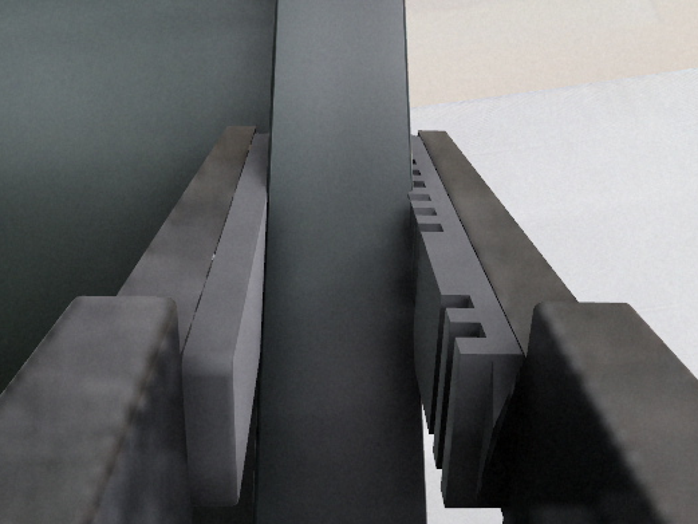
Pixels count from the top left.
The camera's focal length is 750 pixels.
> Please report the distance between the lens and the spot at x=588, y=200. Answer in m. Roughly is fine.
Roughly 0.32 metres.
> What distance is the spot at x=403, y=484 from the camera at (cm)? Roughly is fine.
Roughly 6 centimetres.
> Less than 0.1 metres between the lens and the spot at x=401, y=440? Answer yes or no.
Yes.
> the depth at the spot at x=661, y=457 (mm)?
Roughly 31 millimetres.
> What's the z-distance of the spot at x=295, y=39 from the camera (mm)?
Roughly 80 millimetres.
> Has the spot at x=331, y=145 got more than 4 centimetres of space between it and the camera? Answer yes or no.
Yes.
